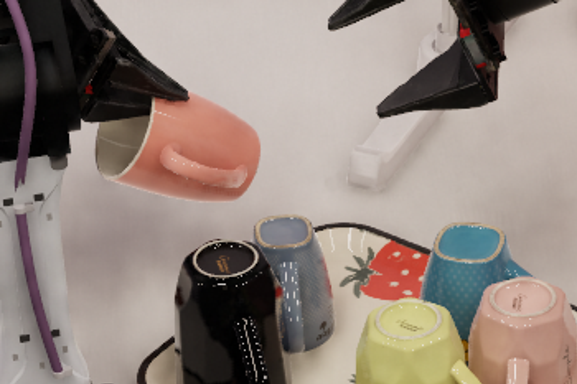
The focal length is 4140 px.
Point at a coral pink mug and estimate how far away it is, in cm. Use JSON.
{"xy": [208, 159], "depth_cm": 305.9}
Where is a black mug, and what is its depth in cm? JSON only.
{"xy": [238, 383], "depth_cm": 298.5}
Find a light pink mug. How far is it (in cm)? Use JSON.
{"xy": [531, 318], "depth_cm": 290.8}
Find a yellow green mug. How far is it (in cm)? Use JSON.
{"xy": [416, 333], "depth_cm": 289.9}
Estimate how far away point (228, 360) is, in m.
2.973
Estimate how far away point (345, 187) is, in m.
3.249
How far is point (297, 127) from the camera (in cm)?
331.8
